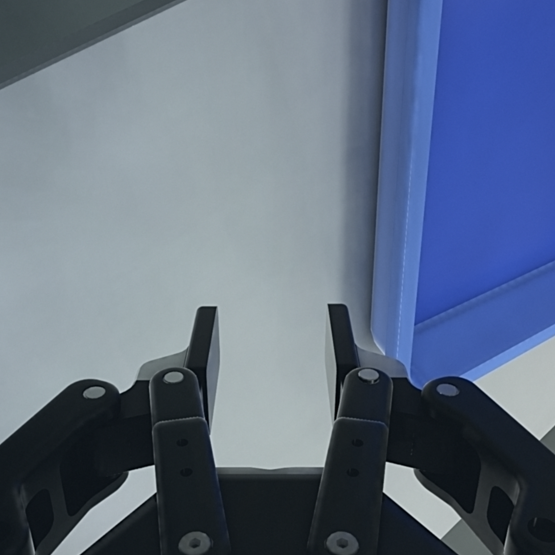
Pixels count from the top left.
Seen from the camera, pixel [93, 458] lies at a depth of 164 mm.
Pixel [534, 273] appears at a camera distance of 518 mm.
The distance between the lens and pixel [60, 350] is 302 mm.
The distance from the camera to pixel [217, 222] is 329 mm.
